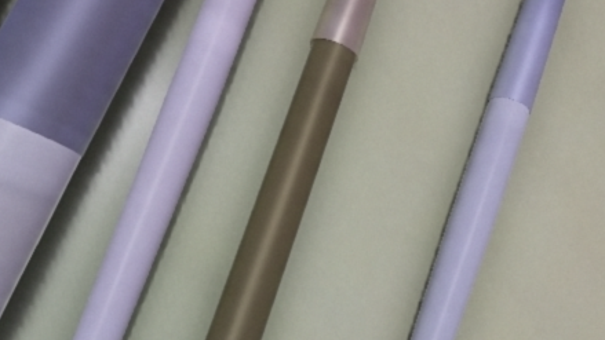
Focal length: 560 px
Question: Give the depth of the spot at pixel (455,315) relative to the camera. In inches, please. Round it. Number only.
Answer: 3

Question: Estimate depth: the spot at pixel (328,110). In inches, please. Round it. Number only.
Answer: 3

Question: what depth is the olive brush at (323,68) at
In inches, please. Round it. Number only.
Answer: 3

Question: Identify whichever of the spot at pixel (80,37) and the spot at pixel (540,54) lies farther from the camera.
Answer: spot at pixel (540,54)

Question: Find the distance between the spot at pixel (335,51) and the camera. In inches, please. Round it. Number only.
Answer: 3

